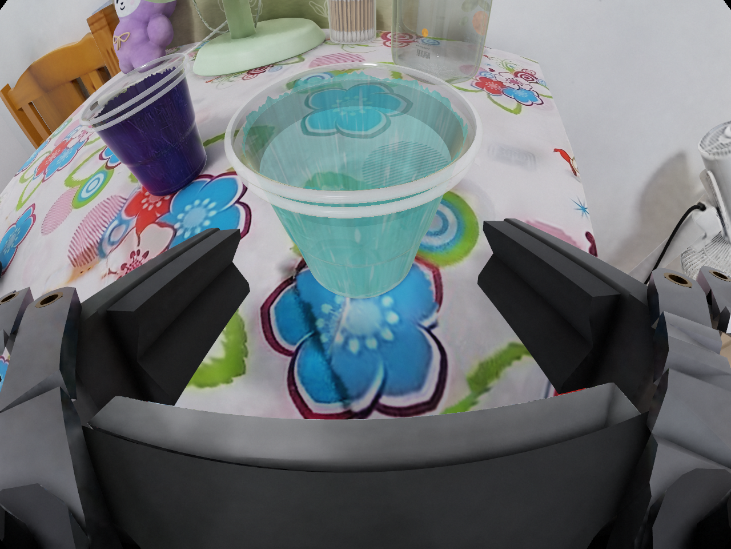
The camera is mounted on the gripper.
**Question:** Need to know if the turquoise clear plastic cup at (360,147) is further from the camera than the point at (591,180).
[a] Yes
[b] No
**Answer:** [b]

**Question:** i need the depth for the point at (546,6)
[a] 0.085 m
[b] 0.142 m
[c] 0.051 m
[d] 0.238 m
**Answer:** [d]

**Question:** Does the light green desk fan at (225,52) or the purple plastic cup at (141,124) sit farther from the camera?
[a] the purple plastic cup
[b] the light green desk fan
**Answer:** [b]

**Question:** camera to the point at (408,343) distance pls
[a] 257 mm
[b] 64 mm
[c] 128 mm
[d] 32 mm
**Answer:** [c]

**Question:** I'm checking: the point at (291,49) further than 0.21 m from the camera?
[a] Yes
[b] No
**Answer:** [a]

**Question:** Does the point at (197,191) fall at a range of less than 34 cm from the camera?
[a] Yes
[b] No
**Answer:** [a]

